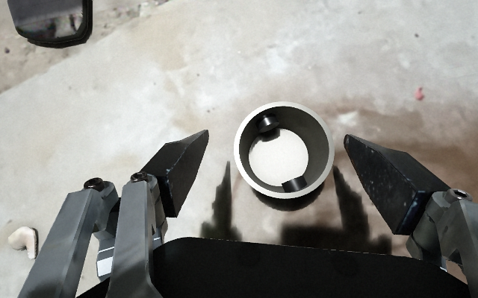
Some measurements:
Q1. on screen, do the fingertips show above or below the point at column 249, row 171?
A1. The fingertips appear above the point at column 249, row 171 in the picture.

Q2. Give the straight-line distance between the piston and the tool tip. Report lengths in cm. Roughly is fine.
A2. 4 centimeters, roughly.

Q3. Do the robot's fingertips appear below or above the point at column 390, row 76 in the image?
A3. In the image, the robot's fingertips are below the point at column 390, row 76.

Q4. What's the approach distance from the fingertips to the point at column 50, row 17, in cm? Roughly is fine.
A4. About 14 centimeters, forward only.

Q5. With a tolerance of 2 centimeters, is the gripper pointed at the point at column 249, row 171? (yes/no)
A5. No

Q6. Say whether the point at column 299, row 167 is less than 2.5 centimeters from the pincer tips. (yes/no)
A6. No

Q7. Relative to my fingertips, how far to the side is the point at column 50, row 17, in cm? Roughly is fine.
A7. 26 centimeters left to line up with the point at column 50, row 17.

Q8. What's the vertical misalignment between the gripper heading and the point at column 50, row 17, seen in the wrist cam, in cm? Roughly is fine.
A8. Roughly 7 centimeters up.

